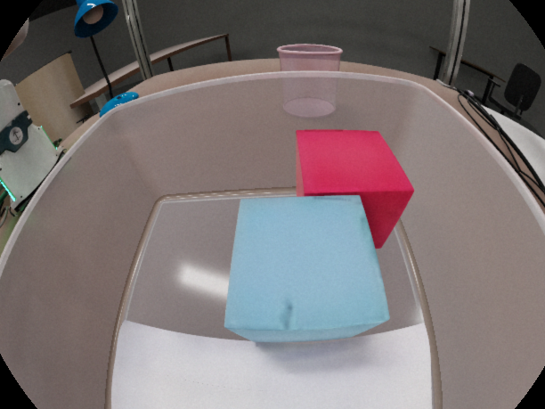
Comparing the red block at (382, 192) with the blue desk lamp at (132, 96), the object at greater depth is the blue desk lamp.
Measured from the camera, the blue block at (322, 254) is 8.2 cm away.
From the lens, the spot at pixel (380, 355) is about 9.4 cm away.
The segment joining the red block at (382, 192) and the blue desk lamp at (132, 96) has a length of 67.3 cm.
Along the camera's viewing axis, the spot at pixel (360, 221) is 9.0 cm out.
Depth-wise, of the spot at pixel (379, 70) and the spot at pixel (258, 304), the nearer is the spot at pixel (258, 304).
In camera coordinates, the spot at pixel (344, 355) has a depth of 9.8 cm.
